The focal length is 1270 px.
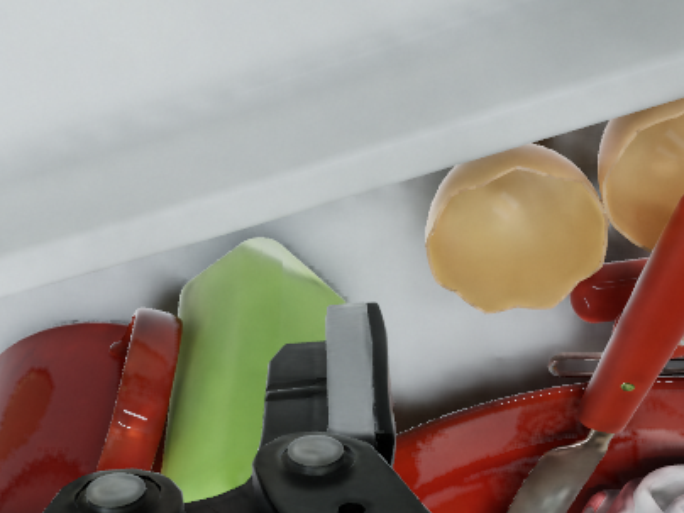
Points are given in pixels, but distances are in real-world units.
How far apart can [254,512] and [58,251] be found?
198 mm

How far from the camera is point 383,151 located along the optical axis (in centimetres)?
29.2

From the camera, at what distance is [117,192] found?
1.009 ft

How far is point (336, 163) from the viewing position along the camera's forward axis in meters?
0.294

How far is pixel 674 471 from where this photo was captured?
38.4 centimetres

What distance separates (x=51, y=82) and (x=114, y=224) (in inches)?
1.49

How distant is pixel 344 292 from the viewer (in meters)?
0.357

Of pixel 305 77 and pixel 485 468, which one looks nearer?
pixel 305 77

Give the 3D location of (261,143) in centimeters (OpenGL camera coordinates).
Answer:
(-1.9, 2.7, -30.2)

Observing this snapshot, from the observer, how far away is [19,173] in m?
0.319

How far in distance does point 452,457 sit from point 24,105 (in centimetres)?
15.9

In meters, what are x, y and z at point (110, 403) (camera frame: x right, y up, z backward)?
(-0.061, -0.039, -0.334)

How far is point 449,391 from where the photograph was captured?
38.3 cm

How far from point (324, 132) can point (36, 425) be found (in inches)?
4.27

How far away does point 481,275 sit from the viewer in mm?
328
